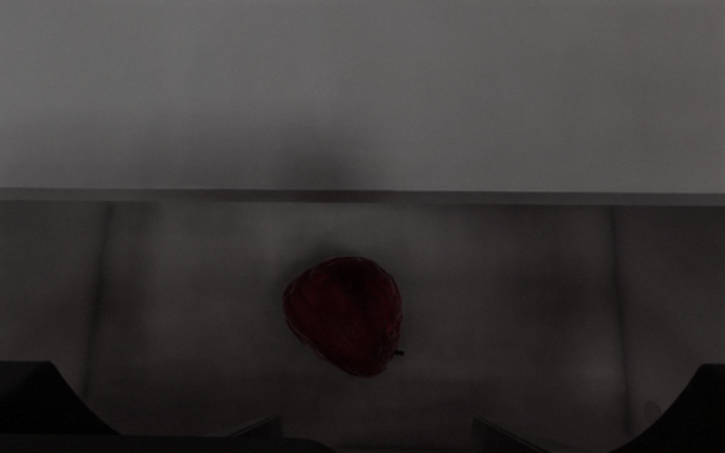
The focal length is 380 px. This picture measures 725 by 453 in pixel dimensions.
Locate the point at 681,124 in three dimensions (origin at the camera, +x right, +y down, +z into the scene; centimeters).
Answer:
(8.6, -2.8, 10.2)

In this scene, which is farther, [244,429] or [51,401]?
[244,429]

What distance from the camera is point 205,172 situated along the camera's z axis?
100 mm

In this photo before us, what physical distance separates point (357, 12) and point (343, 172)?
48mm

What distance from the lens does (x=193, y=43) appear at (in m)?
0.106

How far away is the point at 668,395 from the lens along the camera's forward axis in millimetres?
215

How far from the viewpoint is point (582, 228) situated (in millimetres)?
268

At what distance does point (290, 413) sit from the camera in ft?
0.812

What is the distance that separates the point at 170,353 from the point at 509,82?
26.0 centimetres

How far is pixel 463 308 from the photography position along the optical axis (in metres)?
0.259

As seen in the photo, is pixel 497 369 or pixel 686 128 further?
pixel 497 369

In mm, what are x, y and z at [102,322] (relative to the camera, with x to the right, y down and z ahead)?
(-178, 66, 257)

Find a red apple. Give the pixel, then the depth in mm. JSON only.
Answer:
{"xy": [346, 294], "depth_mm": 198}

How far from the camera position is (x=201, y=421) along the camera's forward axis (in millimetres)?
247

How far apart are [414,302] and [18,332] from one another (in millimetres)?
228

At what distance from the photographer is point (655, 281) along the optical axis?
8.93 inches

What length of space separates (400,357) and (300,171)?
0.190 metres

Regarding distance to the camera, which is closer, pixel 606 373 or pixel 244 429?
pixel 244 429
